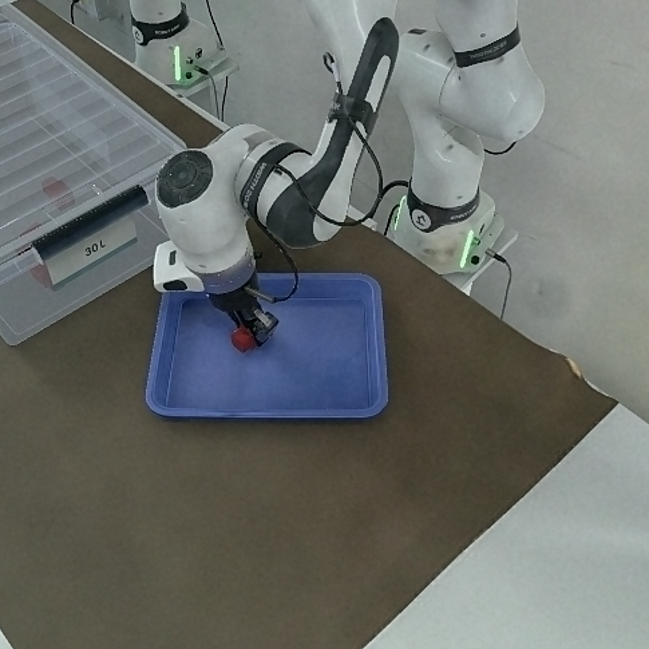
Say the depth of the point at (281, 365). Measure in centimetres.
That's 112.0 centimeters.
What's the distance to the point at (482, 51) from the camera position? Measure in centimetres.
It's roughly 106.6 centimeters from the lens.
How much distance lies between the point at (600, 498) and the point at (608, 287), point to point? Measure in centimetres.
Around 88.5 centimeters.
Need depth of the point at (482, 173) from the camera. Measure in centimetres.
That's 187.6 centimeters.
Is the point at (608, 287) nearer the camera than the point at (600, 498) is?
No
